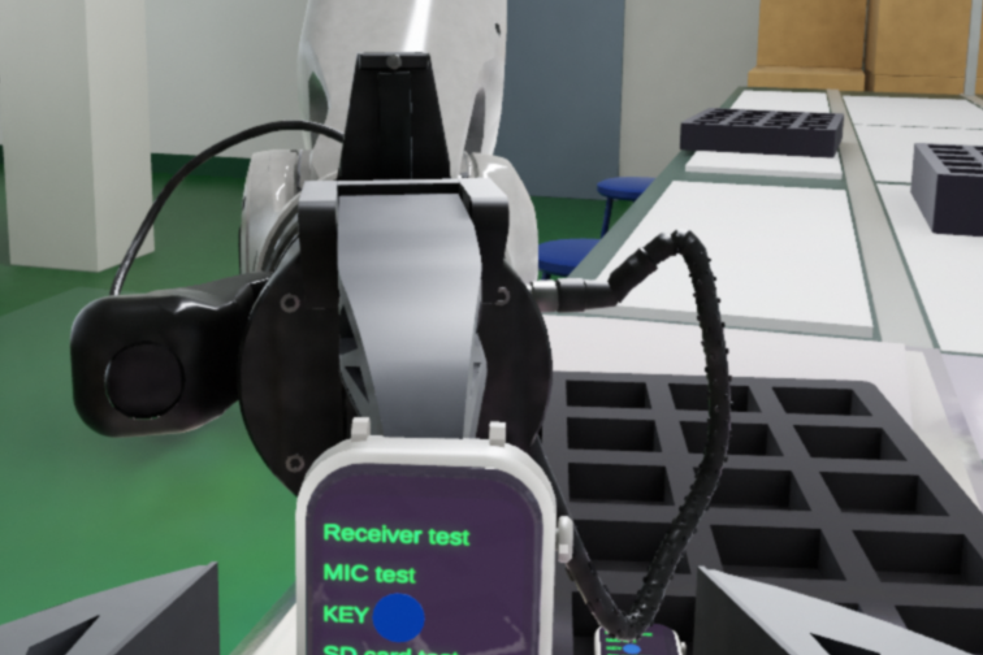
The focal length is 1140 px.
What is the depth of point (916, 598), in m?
0.512
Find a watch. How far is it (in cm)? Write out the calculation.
Position in the image: (450, 627)
Edges: (296, 563), (554, 563)
Span in the image = 554 - 296 = 258 px
Physical span: about 3.6 cm
Depth = focal length * physical span / span in the image = 1140 * 3.6 / 258 = 15.9 cm
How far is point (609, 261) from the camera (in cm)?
136.7
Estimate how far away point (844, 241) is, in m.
1.454
